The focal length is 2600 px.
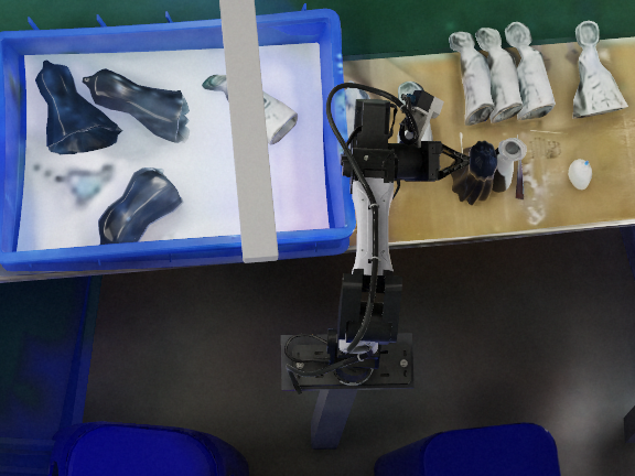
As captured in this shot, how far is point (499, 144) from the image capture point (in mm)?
4375

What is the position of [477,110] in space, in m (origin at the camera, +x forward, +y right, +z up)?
(4.540, 0.280, 0.222)

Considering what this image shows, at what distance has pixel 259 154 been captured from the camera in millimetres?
3761

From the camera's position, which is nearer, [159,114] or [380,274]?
[380,274]

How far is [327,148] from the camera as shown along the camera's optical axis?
4486mm

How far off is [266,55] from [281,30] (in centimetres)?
8.0

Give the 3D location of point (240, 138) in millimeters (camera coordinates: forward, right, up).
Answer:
(3766, -111, 144)

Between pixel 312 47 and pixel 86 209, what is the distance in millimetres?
491

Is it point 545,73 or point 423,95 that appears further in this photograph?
point 545,73

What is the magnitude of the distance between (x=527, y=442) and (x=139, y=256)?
2.638ft

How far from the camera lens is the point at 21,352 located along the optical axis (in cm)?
501.4

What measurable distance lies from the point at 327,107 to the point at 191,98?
0.454 meters

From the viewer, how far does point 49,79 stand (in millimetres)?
4461

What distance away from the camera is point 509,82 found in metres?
4.505

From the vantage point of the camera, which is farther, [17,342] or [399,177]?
[17,342]

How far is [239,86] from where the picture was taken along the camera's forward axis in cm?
378.5

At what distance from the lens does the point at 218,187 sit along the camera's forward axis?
4.470 metres
